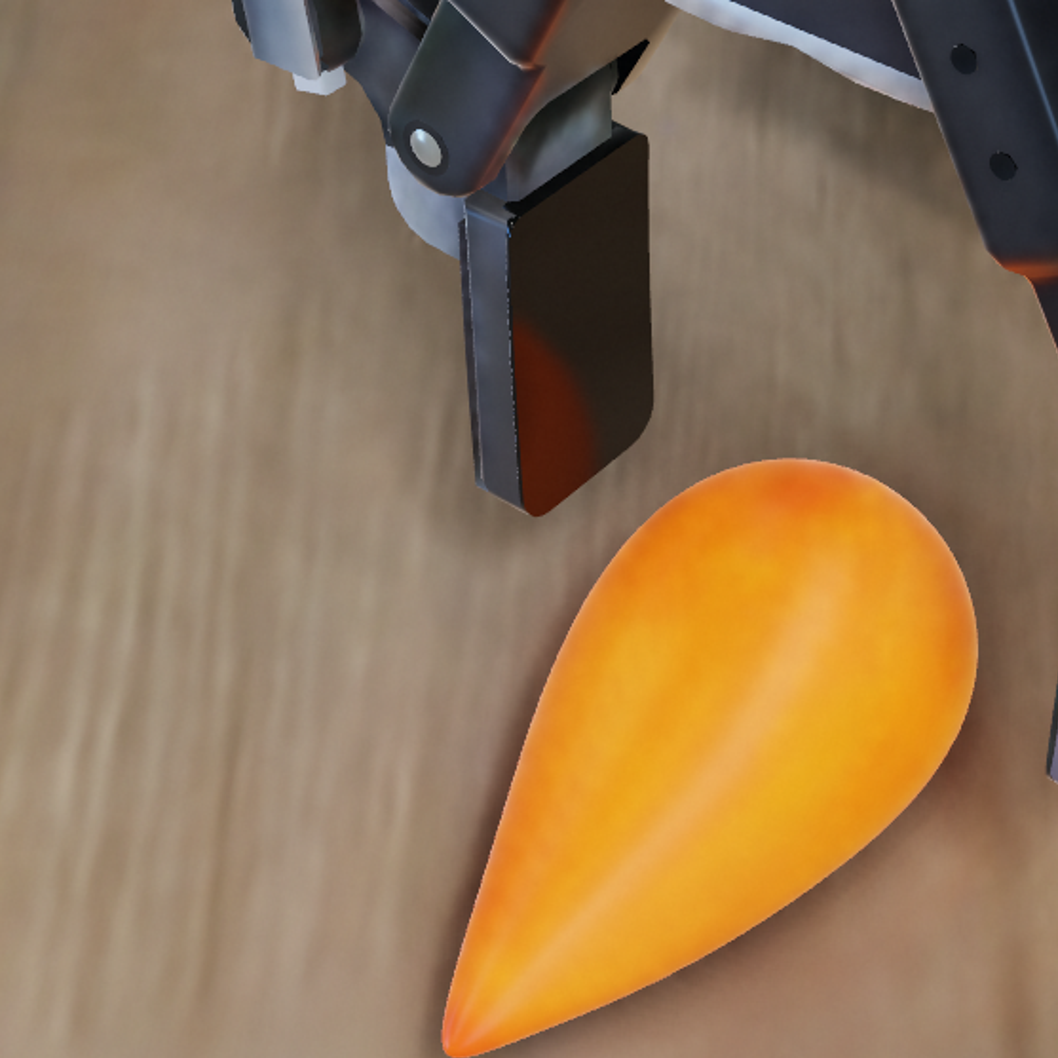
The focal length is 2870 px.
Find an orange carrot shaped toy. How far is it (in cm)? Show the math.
Position in the image: (796, 597)
Edges: (450, 990), (923, 516)
Apparent size = sqrt((923 - 450)**2 + (990 - 516)**2) = 670 px
Real size ~ 6.7 cm
Distance from the camera = focal length * real size / apparent size = 2870 * 6.7 / 670 = 28.7 cm
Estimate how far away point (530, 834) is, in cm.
27.7
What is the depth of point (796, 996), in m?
0.284
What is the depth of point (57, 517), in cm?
33.3
